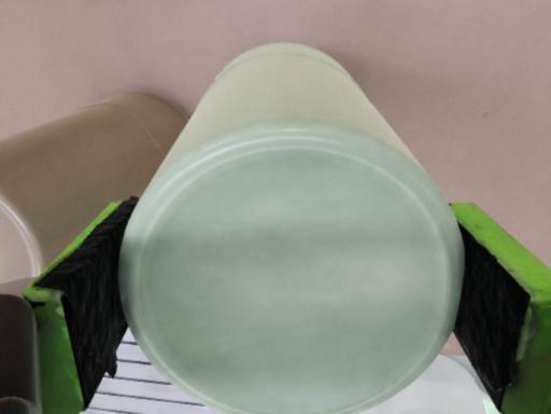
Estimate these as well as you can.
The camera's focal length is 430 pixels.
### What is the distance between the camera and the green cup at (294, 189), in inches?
2.9

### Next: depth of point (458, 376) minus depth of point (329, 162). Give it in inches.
15.4

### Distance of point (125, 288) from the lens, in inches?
3.1

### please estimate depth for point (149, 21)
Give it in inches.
11.0

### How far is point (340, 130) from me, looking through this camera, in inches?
2.7

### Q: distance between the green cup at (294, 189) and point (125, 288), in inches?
1.5

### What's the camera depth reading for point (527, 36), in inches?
9.8

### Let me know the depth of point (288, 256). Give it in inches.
3.1

